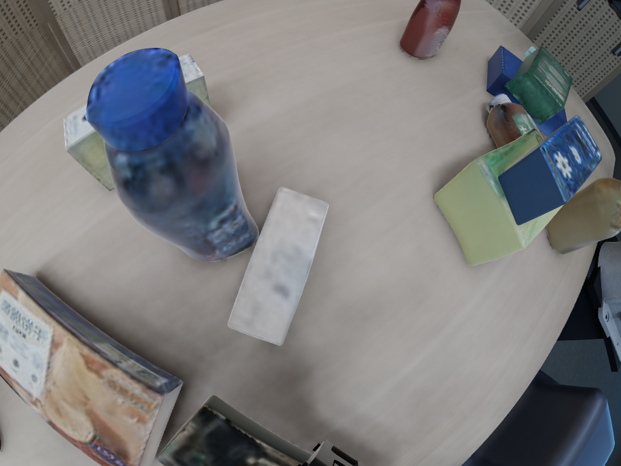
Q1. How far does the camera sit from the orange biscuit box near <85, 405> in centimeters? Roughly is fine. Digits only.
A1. 14

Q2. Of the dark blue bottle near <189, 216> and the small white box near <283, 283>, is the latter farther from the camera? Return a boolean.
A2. True

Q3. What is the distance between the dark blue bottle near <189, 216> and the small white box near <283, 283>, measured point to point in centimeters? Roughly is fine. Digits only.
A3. 7

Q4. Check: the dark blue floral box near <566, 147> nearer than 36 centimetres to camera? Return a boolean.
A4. True

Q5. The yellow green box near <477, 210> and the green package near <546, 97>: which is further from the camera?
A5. green package

